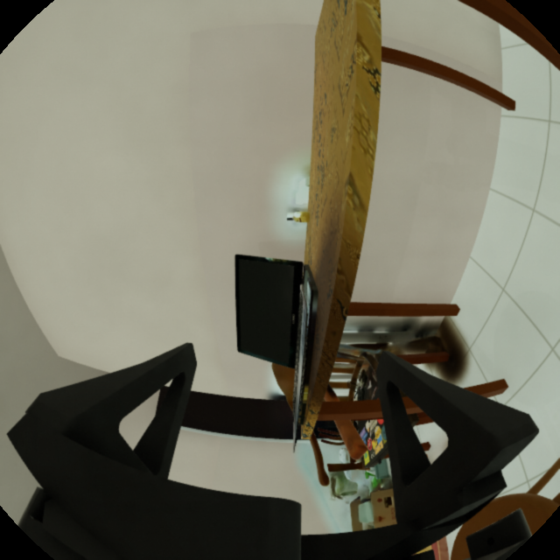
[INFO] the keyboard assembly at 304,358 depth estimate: 44.3 cm
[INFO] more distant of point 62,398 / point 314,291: point 314,291
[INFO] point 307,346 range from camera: 49.0 cm
